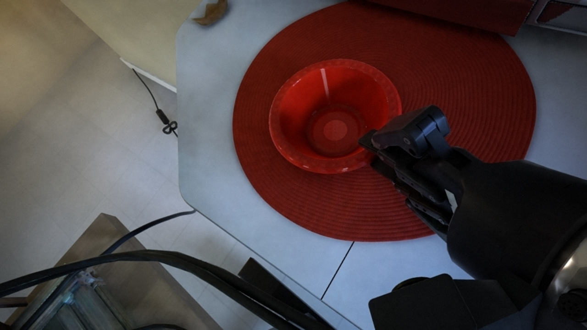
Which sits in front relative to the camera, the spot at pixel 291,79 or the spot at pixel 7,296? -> spot at pixel 291,79
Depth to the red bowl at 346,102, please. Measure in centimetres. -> 37.7
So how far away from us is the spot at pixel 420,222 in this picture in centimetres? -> 30.6
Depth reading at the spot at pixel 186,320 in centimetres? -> 32.0
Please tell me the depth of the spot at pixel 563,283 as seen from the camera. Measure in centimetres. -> 11.3
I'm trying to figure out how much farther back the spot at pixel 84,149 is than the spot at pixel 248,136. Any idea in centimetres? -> 109.8
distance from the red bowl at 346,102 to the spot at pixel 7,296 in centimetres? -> 171.7
